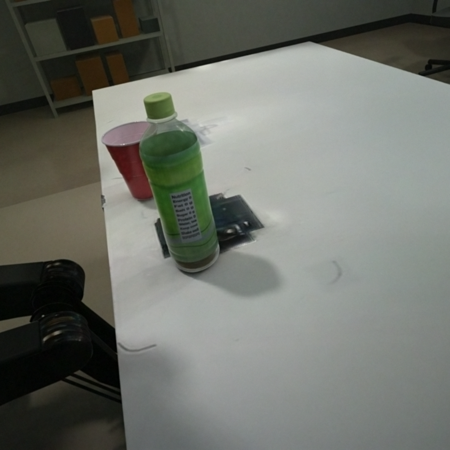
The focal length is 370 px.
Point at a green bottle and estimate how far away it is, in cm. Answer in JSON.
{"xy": [176, 146], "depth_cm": 37.2}
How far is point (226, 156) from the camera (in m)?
0.726
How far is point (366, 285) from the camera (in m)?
0.422
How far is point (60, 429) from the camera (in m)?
1.109
